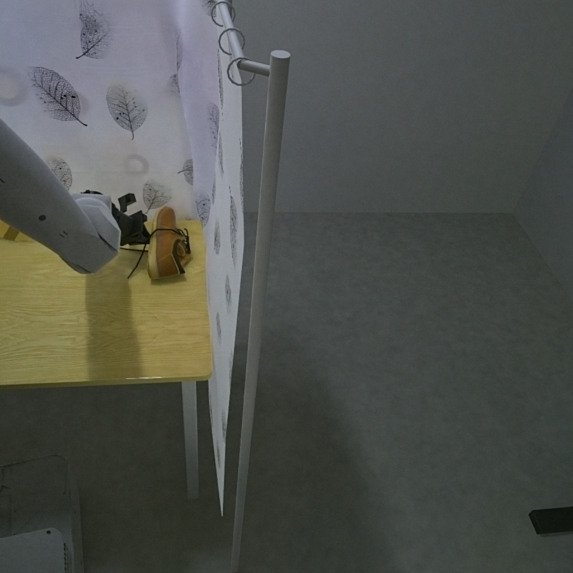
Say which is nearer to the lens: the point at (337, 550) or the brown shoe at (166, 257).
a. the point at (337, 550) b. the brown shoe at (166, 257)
b
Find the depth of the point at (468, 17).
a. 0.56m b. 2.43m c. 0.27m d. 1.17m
b
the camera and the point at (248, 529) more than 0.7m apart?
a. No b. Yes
b
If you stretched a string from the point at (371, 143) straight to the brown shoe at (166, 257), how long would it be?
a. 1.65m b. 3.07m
a
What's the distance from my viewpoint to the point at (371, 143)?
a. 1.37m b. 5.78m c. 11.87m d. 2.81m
d
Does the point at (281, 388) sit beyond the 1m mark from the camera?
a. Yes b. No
a
